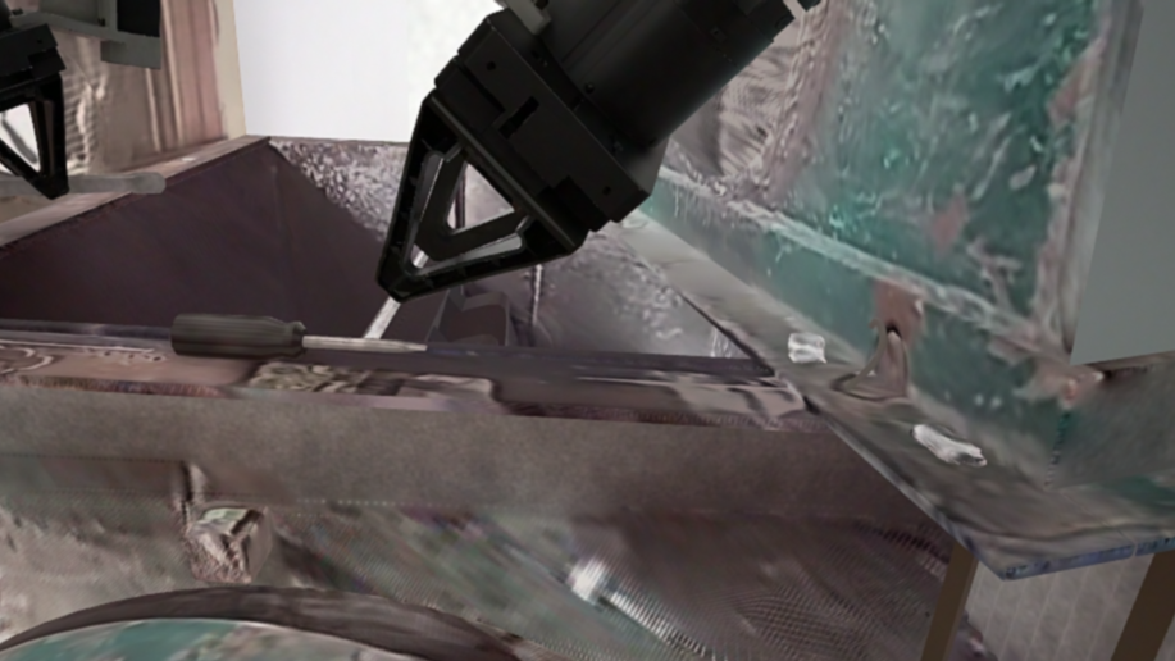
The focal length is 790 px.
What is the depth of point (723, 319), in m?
0.442
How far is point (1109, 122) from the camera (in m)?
0.236
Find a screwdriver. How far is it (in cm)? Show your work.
Pixel: (262, 345)
Endpoints: (169, 334), (426, 347)
Apparent size = sqrt((426 - 169)^2 + (347 - 334)^2) = 257 px
Physical size: about 11.6 cm
Depth = focal length * physical size / apparent size = 790 * 11.6 / 257 = 35.7 cm
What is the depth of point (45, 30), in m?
0.452
